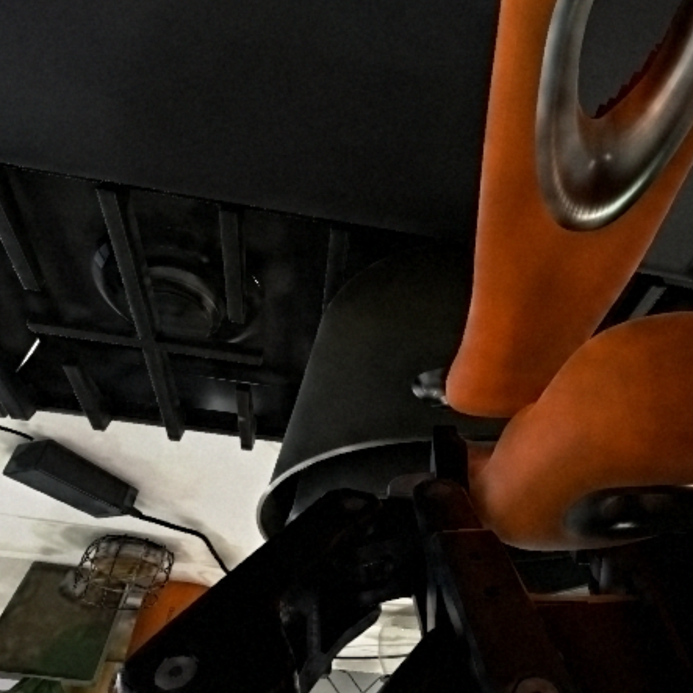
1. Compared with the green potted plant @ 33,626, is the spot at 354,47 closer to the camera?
yes
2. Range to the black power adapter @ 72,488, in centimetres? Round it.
60 cm
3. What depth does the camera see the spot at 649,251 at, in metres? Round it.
0.29 m
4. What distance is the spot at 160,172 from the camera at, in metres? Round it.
0.29 m
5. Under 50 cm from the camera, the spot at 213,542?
no
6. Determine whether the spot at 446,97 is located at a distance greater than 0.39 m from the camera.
no
